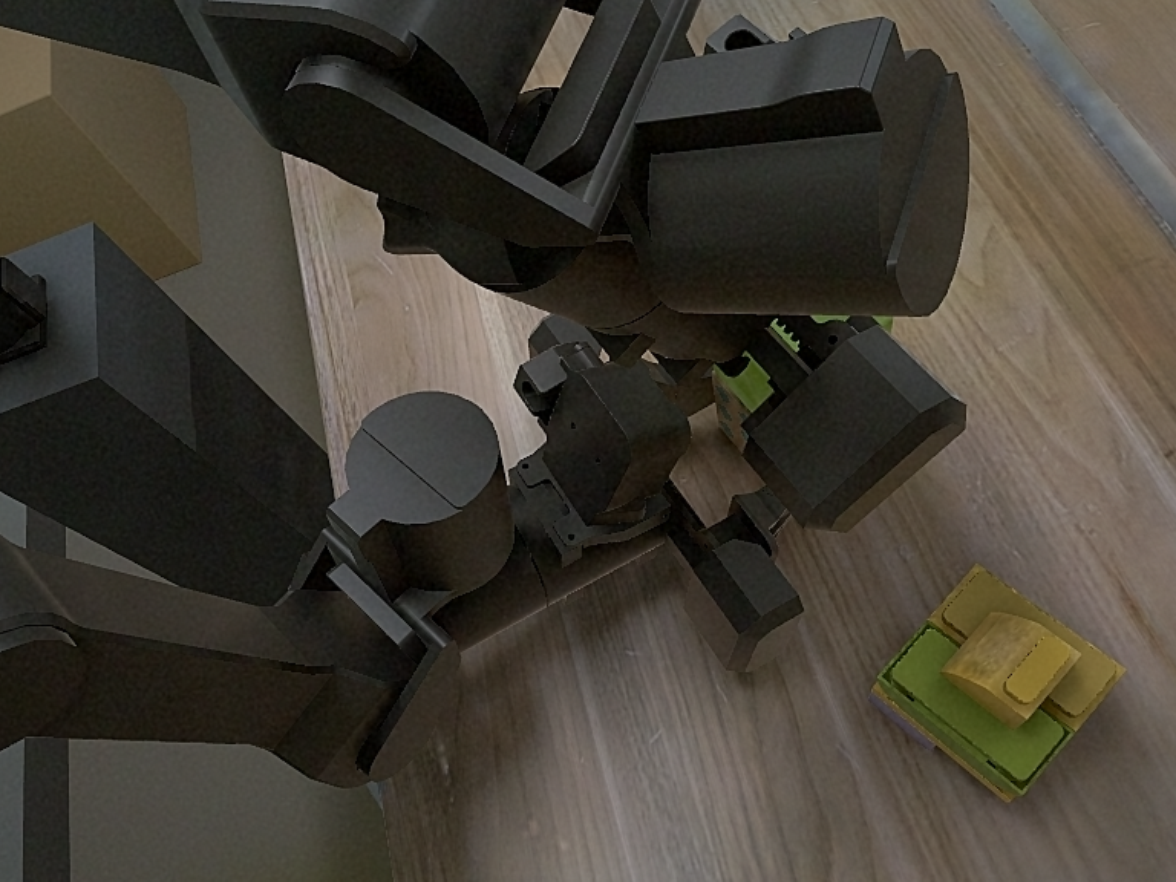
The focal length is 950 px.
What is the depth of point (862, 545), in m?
0.46
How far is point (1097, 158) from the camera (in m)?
0.51
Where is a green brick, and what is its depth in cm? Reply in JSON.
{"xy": [960, 726], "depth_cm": 36.3}
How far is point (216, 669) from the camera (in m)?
0.29
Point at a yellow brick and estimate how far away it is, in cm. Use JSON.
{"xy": [1029, 663], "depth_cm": 34.0}
